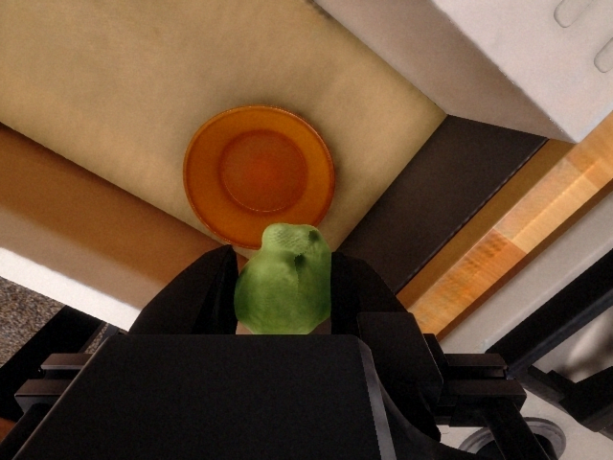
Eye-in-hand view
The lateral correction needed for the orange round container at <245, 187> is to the left.
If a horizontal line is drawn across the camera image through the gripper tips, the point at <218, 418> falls below it.
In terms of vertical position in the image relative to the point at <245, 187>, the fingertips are further down.
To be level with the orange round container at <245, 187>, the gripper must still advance 10 cm.
